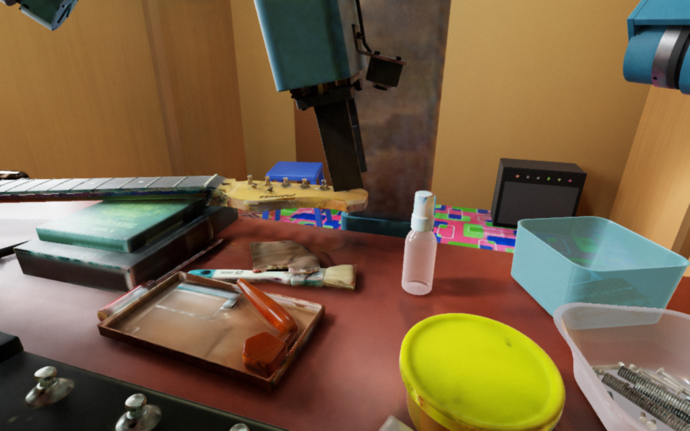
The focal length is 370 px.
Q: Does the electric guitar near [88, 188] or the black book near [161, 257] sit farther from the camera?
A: the electric guitar
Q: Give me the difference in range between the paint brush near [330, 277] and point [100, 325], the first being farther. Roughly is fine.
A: 7 centimetres
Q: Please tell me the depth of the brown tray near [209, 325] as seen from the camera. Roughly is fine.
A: 31 centimetres
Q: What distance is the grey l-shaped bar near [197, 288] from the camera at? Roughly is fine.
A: 36 centimetres
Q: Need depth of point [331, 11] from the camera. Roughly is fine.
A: 20 centimetres
